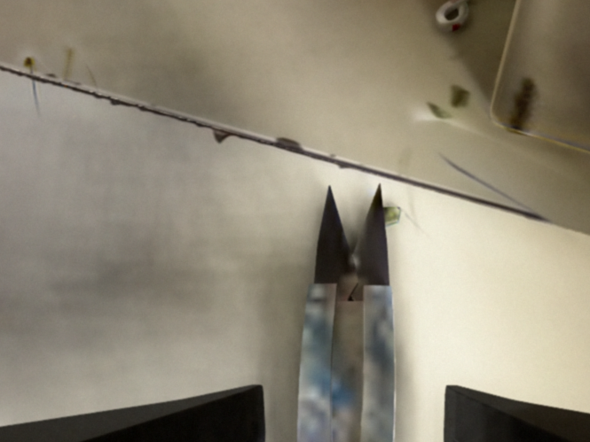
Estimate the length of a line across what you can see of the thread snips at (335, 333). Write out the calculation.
Actual span ≈ 2.4 cm
Edges: (302, 333), (394, 333)
Apparent span = 394 − 302 = 92 px
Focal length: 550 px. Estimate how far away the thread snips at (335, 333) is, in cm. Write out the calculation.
Depth = focal length × actual span ÷ apparent span = 550 × 2.4 ÷ 92 = 14.3 cm
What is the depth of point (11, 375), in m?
0.150
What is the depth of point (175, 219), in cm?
18.0
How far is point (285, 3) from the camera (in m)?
0.246
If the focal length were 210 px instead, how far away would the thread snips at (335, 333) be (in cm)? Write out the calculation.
Depth = focal length × actual span ÷ apparent span = 210 × 2.4 ÷ 92 = 5.5 cm
